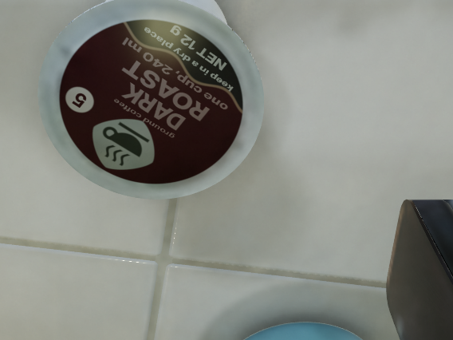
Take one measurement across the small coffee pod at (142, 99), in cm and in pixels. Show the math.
Physical span: about 5.0 cm
Opposite edges: (38, 99), (263, 99)
Span in pixels = 263 - 38 = 225 px
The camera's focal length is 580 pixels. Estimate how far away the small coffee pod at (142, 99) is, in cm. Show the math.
Depth = focal length * physical span / span in pixels = 580 * 5.0 / 225 = 12.9 cm
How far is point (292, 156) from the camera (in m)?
0.19
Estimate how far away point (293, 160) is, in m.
0.19
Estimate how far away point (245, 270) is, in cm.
21.9
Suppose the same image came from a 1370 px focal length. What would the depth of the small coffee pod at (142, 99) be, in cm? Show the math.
Depth = focal length * physical span / span in pixels = 1370 * 5.0 / 225 = 30.4 cm
